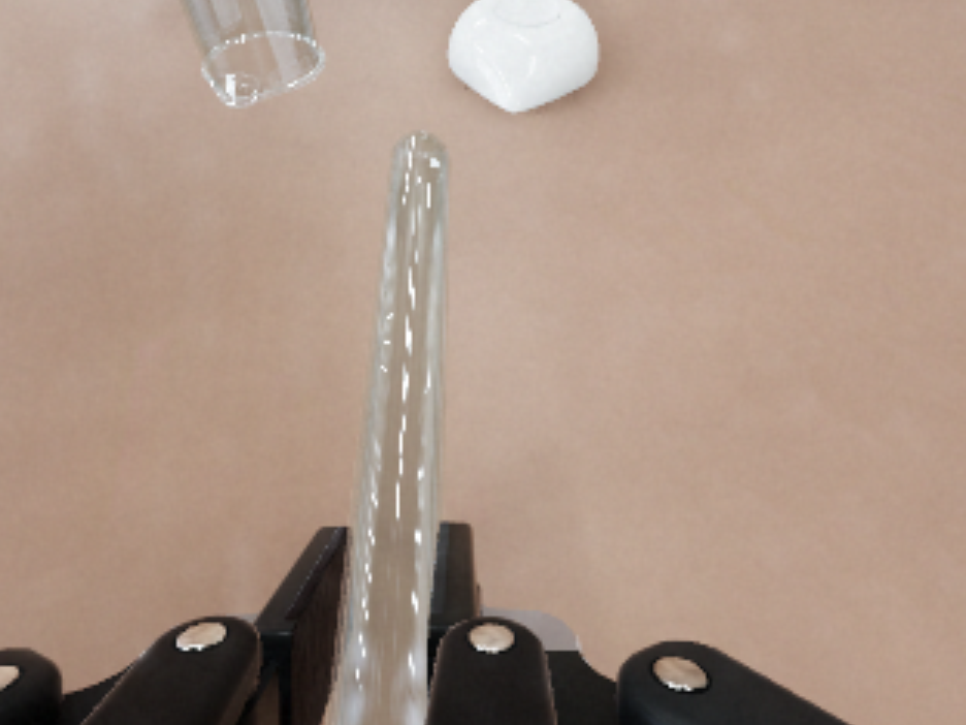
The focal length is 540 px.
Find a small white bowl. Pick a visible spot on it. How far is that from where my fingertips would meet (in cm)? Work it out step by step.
Where the fingertips would meet: pixel (395, 575), depth ≈ 10.4 cm
Small white bowl: pixel (500, 35), depth ≈ 22.3 cm
Ahead = object depth - fingertip depth = 22.3 - 10.4 = 11.9 cm
Right of the fingertips ≈ 2.8 cm
Down from the fingertips ≈ -17.0 cm
Total distance = sqrt(ahead^2 + right^2 + down^2) = sqrt(11.9^2 + 2.8^2 + (-17.0)^2) = 20.9 cm
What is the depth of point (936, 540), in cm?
13.5
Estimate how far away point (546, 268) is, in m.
0.183
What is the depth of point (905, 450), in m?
0.148
